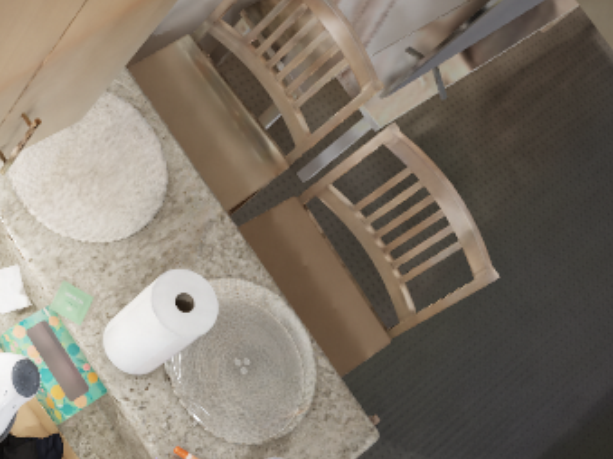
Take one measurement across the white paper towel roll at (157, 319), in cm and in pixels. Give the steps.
Real span ≈ 14.2 cm
Edges: (139, 294), (181, 350)
Span in pixels = √((181 − 139)² + (350 − 294)²) = 70 px
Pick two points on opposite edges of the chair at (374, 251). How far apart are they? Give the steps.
Real span ≈ 46.3 cm
Edges: (323, 175), (422, 321)
Span in pixels = √((422 − 323)² + (321 − 175)²) = 176 px
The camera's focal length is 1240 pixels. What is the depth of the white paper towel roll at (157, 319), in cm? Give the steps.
Distance = focal length × real span / span in pixels = 1240 × 14.2 / 70 = 251.5 cm
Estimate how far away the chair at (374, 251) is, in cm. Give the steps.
Distance = focal length × real span / span in pixels = 1240 × 46.3 / 176 = 326.2 cm
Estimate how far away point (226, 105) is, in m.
3.42
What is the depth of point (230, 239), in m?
2.89
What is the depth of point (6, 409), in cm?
219.6
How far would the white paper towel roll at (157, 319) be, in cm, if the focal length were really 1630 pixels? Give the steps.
Distance = focal length × real span / span in pixels = 1630 × 14.2 / 70 = 330.7 cm
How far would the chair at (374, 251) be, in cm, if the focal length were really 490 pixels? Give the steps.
Distance = focal length × real span / span in pixels = 490 × 46.3 / 176 = 128.9 cm
